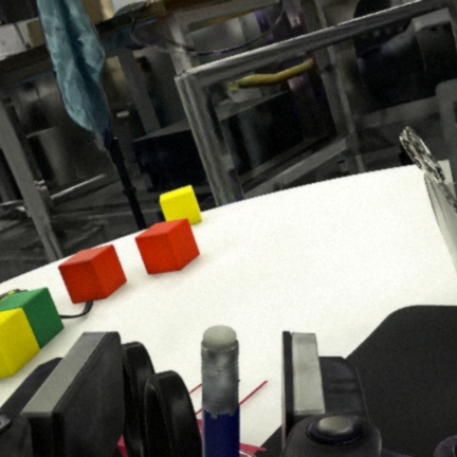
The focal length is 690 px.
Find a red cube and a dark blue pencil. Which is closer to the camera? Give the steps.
Red cube: pixel (175, 255), depth ≈ 80.9 cm
Dark blue pencil: pixel (217, 414), depth ≈ 13.4 cm
Depths: 13.4 < 80.9
Closer to the camera: dark blue pencil
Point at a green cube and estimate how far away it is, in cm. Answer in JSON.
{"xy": [35, 314], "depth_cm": 69.5}
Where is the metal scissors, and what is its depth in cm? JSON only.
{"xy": [434, 169], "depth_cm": 41.6}
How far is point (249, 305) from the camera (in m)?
0.648
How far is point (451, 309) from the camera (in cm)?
51.5
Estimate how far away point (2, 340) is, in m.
0.641
